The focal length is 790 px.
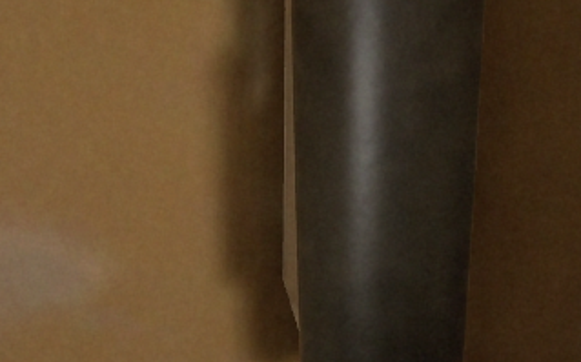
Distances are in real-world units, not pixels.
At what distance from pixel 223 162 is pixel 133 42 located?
0.020 m

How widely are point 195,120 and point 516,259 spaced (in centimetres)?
5.7

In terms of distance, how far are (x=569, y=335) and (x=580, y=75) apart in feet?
0.152

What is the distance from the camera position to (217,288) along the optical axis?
0.380ft

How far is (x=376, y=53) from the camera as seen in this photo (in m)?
0.075

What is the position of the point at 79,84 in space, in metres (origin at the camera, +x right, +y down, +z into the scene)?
(-0.026, -0.012, 0.101)

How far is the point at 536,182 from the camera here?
0.404 ft

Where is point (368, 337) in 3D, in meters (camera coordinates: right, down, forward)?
(0.009, 0.017, 0.086)

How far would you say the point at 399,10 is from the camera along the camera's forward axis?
2.88 inches

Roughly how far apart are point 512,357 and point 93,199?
75mm

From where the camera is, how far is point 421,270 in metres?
0.083

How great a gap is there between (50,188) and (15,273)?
1.3cm

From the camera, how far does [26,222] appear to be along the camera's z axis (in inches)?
4.15

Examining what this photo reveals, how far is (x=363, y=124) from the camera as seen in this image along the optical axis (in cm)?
7.8

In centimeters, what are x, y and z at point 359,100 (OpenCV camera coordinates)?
(0.7, -0.8, 7.7)

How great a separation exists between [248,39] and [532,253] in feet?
0.195

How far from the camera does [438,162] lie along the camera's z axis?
3.12 inches

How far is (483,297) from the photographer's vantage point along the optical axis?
0.128m
